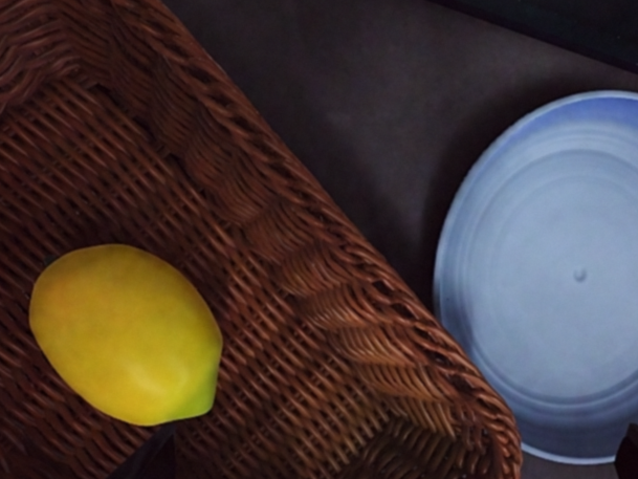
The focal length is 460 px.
Estimate how far point (242, 266) lies from the yellow lemon located at (108, 351) in the physical scene. In cm, please. Answer: 7.1cm
Is point (419, 246) farther from the camera than the yellow lemon located at (108, 351), or is it the other way around? Answer: It would be point (419, 246).
What depth would a depth sensor at the camera report for point (363, 62) (cm)? Answer: Looks like 23.3cm.
Range to point (263, 98) (cm)? Answer: Its depth is about 22.8cm.
How far away does point (636, 64) sit from the point where this was shot (cm)? Answer: The depth is 24.3cm.
Point (636, 64) and point (363, 62): distance (cm)? Answer: About 15.7cm apart.
I'm checking: point (556, 168) further than 56cm from the camera? (yes/no) Answer: No.
